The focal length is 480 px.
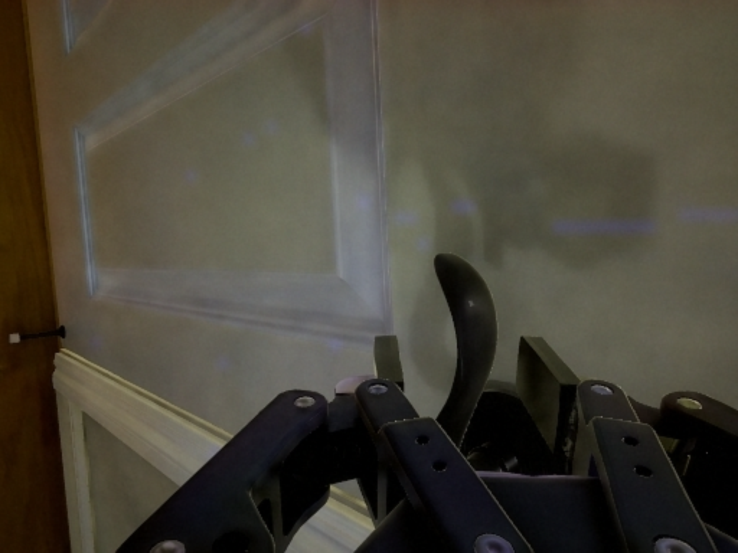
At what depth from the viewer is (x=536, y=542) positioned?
76 millimetres

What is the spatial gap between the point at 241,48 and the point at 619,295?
1.084 feet

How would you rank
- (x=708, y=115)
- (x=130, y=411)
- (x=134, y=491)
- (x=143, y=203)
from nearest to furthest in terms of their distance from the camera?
(x=708, y=115)
(x=143, y=203)
(x=130, y=411)
(x=134, y=491)

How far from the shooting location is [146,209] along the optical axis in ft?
1.717

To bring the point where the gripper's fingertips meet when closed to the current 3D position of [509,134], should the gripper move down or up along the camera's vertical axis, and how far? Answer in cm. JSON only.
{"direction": "up", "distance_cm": 9.4}

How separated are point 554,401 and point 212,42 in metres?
0.403

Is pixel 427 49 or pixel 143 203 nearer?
pixel 427 49

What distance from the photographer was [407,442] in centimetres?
9.2

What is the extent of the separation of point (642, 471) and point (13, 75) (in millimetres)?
1063

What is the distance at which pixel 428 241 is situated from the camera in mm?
253

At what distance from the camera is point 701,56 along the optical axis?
6.42 inches

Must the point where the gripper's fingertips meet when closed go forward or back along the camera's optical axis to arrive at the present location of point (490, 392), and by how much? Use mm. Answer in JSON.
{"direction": "forward", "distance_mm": 58}

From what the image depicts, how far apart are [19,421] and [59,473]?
4.95 inches

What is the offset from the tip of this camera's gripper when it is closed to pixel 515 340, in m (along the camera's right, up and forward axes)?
(0.038, 0.000, 0.053)

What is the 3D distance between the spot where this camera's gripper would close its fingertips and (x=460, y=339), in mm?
9

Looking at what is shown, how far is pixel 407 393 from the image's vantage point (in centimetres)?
27.4

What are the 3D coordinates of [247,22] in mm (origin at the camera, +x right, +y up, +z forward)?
(-94, 196, 368)

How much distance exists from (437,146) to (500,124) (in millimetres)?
36

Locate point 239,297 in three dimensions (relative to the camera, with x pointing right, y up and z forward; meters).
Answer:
(-0.113, -0.018, 0.416)

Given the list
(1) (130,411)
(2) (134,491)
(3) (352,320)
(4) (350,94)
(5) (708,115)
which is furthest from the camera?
(2) (134,491)

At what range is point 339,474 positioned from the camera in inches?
4.59

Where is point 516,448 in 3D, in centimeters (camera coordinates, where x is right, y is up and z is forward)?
(6.7, -7.9, 21.8)

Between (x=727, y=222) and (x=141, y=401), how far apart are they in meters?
0.594

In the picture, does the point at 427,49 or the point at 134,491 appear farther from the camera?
the point at 134,491

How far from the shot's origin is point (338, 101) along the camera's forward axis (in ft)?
0.977

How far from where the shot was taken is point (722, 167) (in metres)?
0.162

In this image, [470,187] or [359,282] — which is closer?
[470,187]
